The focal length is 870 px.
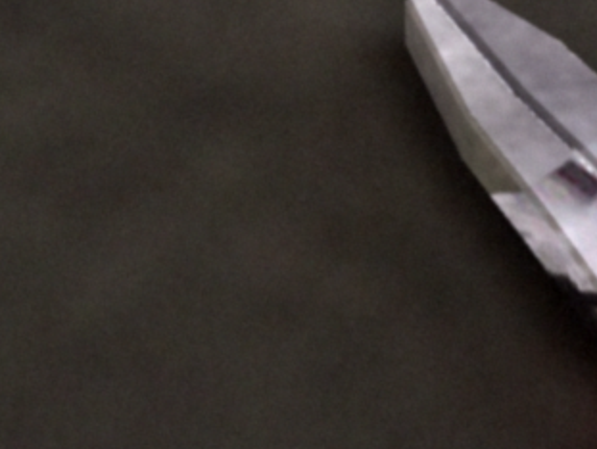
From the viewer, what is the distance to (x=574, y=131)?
11.8 centimetres

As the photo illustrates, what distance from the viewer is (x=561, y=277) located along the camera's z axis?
11.1 centimetres

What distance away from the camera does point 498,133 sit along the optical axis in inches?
4.68

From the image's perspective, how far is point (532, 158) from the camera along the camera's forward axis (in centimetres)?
11.5

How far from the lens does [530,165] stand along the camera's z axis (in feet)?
0.376
